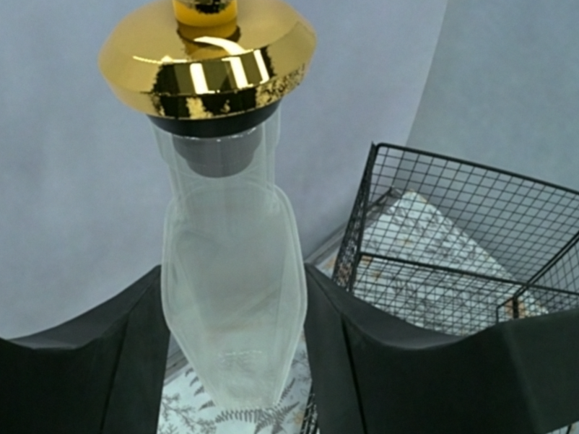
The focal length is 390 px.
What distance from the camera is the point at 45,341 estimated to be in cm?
5.9

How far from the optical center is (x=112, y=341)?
7.7 centimetres

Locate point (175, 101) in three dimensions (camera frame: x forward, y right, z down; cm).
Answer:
(5.2, -1.6, -1.7)

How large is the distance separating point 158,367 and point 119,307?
0.121 feet

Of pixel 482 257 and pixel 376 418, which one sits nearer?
pixel 376 418

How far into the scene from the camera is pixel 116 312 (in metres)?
0.086

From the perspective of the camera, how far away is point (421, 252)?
0.527 m

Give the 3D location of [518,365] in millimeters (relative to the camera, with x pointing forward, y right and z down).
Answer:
(32, 23, 14)

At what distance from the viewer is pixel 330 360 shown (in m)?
0.102

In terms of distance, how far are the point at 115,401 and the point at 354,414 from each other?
5.5cm

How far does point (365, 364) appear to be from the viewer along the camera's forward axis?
3.03 inches

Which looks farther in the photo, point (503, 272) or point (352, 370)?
point (503, 272)

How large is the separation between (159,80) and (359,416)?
0.077m

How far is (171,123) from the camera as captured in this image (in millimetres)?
62

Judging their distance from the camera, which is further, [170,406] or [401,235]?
[401,235]

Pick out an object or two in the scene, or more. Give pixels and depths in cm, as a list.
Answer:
- black wire basket (373, 151): 30.4 cm
- translucent bottle (229, 200): 8.2 cm

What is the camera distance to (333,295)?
0.346 ft

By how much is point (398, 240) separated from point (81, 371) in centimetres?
51.4
